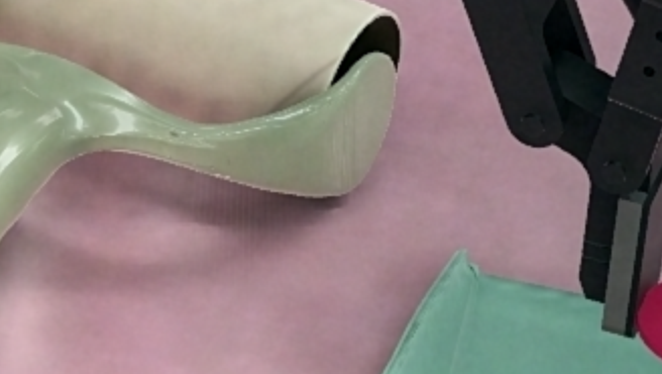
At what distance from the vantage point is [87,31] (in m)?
0.98

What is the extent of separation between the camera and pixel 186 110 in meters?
0.98

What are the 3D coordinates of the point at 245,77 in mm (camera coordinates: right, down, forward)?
(-21, -26, 966)

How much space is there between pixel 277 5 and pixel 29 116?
7.5cm

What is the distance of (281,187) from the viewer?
0.95 meters

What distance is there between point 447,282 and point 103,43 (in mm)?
109

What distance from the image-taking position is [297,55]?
961 mm

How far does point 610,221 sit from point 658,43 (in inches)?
2.16

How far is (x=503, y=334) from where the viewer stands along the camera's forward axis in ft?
3.09

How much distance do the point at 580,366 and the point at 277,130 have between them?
0.09m

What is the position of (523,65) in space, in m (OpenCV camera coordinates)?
(0.039, -0.024, 0.803)

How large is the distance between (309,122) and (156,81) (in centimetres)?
5.1

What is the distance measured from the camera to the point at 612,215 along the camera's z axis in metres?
0.82

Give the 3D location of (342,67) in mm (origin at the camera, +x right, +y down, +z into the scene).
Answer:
(3, -30, 998)

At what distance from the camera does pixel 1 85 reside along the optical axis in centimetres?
94.3

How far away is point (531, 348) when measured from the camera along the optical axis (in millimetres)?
939

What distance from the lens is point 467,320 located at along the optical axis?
0.94 meters
